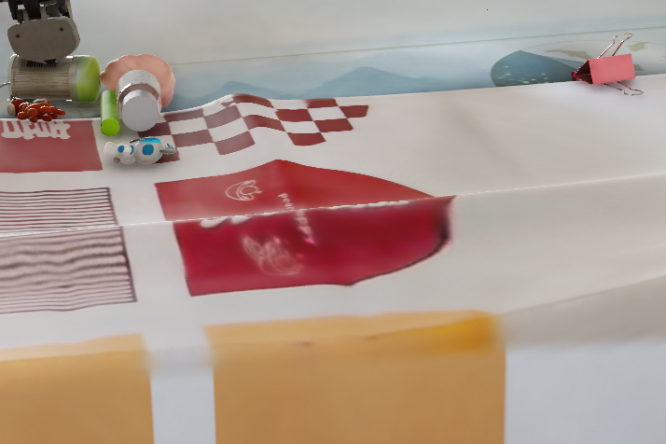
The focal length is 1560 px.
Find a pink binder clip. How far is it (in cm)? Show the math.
Pixel: (619, 65)
Opposite edges: (571, 75), (633, 63)
Apparent size = √((633 - 571)² + (75 - 63)²) = 63 px
Physical size ≈ 5.6 cm
Distance = focal length × physical size / apparent size = 1560 × 5.6 / 63 = 138.7 cm
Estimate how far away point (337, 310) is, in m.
1.007
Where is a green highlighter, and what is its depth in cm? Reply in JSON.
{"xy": [114, 122], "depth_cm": 131.5}
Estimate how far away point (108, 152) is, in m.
1.243
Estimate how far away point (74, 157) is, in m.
1.275
